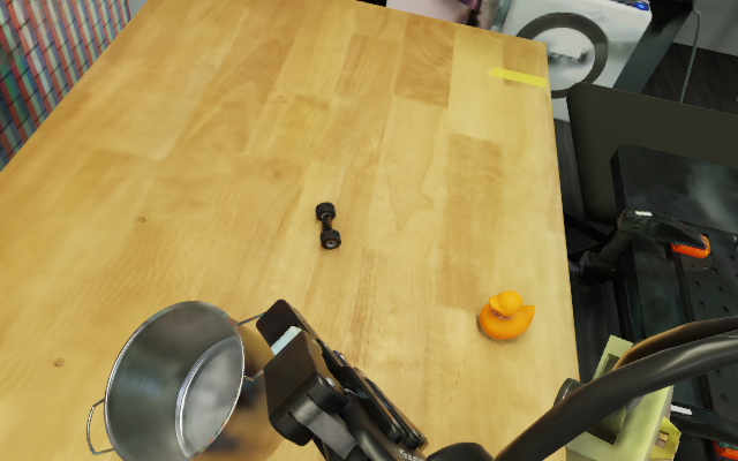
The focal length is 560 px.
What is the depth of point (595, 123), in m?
1.256
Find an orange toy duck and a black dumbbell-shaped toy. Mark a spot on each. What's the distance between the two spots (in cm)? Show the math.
Orange toy duck: pixel (496, 315), depth ≈ 51.7 cm
Black dumbbell-shaped toy: pixel (332, 241), depth ≈ 56.2 cm
Offset in the image plane ≈ 16.7 cm
Depth offset = 56.2 − 51.7 = 4.5 cm
Distance = √(offset in the image plane² + depth offset²) = √(16.7² + 4.5²) = 17.3 cm
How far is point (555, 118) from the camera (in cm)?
203.1
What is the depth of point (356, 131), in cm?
69.8
